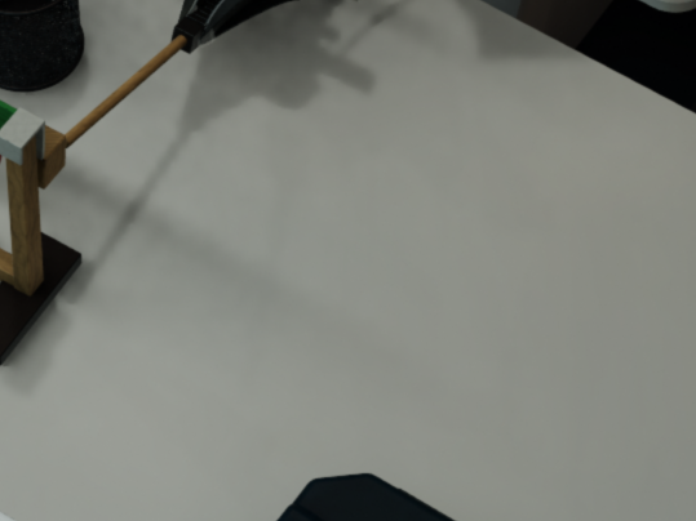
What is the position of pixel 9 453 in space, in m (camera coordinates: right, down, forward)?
(-0.226, 0.129, 2.926)

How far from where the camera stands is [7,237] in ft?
9.907

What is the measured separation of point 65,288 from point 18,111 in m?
0.195

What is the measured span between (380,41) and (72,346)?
333mm

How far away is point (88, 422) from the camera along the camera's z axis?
9.648 feet

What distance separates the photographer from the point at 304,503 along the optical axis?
2810 millimetres

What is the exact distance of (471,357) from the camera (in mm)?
2977

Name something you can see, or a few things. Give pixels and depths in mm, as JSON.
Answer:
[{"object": "black basket", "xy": [10, 54], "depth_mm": 3052}]

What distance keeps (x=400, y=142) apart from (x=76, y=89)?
23.2 cm

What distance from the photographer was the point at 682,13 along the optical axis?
389.5 centimetres

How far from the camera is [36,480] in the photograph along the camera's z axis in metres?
2.915

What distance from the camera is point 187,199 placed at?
3041 mm

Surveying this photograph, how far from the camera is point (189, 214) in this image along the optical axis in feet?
9.955

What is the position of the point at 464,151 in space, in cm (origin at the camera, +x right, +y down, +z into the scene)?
(8.1, -7.6, 306.9)

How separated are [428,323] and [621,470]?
0.171 metres
